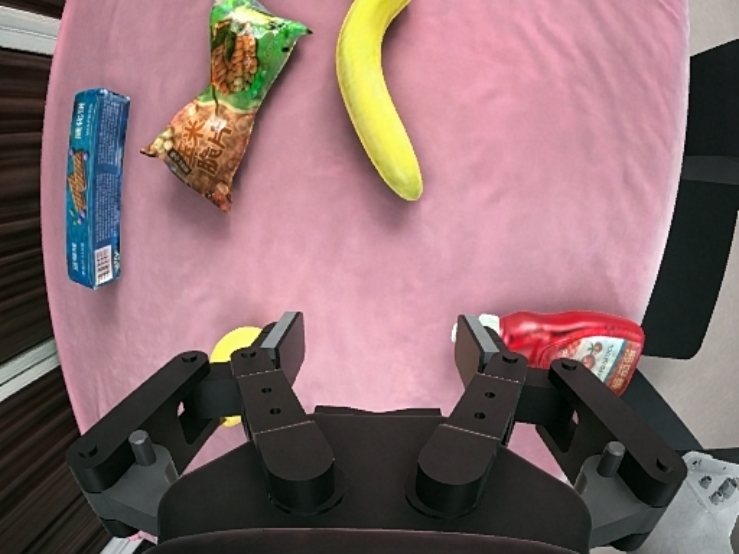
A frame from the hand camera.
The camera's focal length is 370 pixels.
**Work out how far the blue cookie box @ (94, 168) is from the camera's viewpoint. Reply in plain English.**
The z-distance from the camera to the blue cookie box @ (94, 168) is 0.292 m.

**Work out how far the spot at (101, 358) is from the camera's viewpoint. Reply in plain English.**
The z-distance from the camera to the spot at (101, 358) is 0.416 m.

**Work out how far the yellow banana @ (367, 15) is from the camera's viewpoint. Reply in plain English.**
The z-distance from the camera to the yellow banana @ (367, 15) is 0.230 m.

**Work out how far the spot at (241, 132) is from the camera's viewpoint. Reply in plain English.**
The z-distance from the camera to the spot at (241, 132) is 0.286 m.

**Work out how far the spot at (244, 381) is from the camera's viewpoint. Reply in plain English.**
The z-distance from the camera to the spot at (244, 381) is 0.085 m.

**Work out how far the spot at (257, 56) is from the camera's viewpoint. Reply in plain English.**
The z-distance from the camera to the spot at (257, 56) is 0.254 m.

